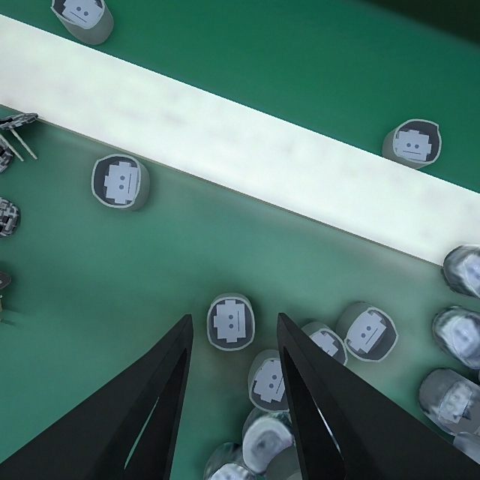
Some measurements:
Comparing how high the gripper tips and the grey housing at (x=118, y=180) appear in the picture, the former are lower.
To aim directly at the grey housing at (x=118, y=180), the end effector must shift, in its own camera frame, up.
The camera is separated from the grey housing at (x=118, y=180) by 11 centimetres.
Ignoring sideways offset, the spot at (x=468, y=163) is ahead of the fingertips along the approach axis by 6 centimetres.
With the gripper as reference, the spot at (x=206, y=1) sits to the left.
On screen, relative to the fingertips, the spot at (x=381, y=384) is lower.
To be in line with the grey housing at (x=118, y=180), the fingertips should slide 6 centimetres to the left.
